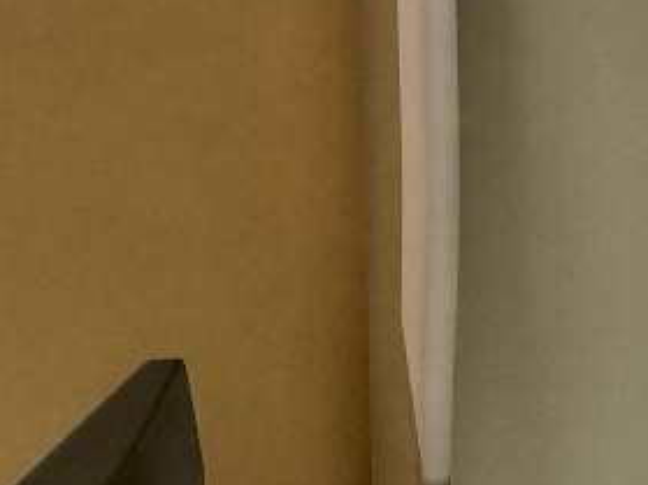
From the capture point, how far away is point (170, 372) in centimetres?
11.0

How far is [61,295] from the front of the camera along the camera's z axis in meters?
0.157

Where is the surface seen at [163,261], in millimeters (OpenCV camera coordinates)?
(-17, 2, 155)

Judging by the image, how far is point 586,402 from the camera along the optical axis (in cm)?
16.4

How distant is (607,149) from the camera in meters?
0.159

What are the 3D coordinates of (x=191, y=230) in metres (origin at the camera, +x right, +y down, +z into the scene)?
(-0.014, -0.001, 0.154)

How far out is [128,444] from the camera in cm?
9.7

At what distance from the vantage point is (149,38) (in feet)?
0.495

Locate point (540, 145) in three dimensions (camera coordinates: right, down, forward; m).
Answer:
(0.024, -0.011, 0.159)

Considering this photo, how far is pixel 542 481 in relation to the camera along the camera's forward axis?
0.546ft

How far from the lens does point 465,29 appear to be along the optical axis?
0.157 meters

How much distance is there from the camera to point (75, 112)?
153 mm
